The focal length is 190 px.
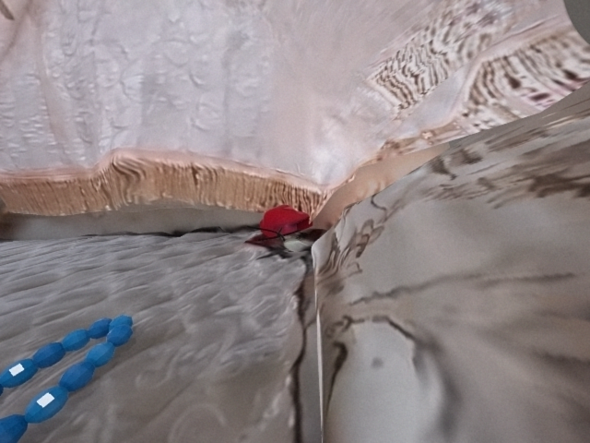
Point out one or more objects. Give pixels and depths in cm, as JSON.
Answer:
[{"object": "blue beaded bracelet", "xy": [122, 332], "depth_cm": 9.9}]

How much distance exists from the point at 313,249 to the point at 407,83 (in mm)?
187

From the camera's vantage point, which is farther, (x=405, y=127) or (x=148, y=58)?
(x=148, y=58)

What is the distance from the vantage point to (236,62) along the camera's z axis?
21.7 centimetres

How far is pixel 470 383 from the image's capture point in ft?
0.19

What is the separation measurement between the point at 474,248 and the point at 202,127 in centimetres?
26.1

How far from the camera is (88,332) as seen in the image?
103 millimetres

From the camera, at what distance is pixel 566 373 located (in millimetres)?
47

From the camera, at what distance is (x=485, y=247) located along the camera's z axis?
8.0 cm

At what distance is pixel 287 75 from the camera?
0.22m

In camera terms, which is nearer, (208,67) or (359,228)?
(359,228)

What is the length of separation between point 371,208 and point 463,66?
15.1 cm

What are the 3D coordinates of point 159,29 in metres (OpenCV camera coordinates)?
(-0.159, -0.224, 0.217)

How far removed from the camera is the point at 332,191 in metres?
0.22

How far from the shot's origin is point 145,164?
21.0 cm

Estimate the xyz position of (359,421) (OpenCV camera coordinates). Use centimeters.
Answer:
(2.3, 7.1, 6.6)

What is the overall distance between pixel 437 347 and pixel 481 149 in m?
0.14

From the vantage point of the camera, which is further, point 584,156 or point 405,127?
point 405,127
